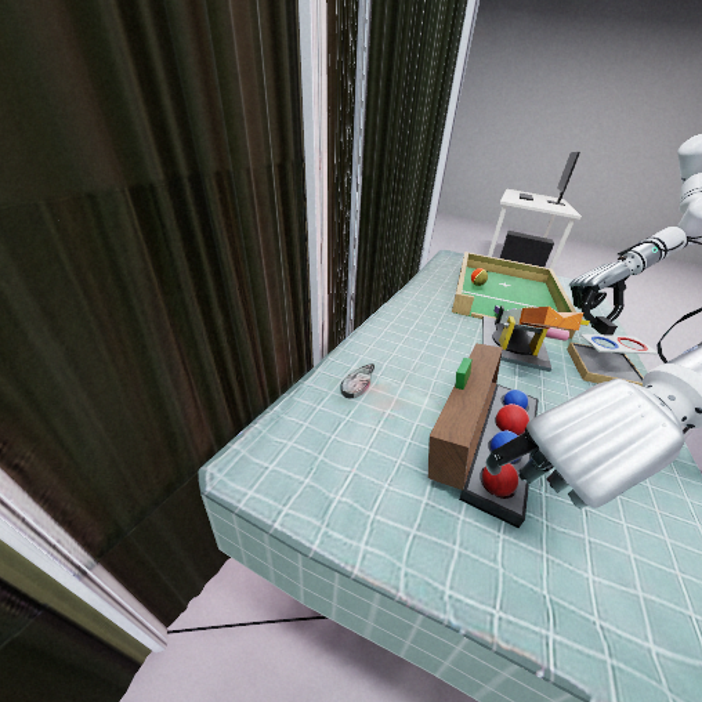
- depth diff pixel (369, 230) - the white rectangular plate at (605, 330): 75.2 centimeters.
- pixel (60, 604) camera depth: 56.5 centimeters.
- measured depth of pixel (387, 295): 160.9 centimeters.
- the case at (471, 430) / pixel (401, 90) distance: 128.3 centimeters.
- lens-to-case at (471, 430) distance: 32.0 centimeters.
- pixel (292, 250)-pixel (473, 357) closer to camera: Pixel (473, 357).
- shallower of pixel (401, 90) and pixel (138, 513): Pixel (138, 513).
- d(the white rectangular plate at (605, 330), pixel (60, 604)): 108.9 centimeters.
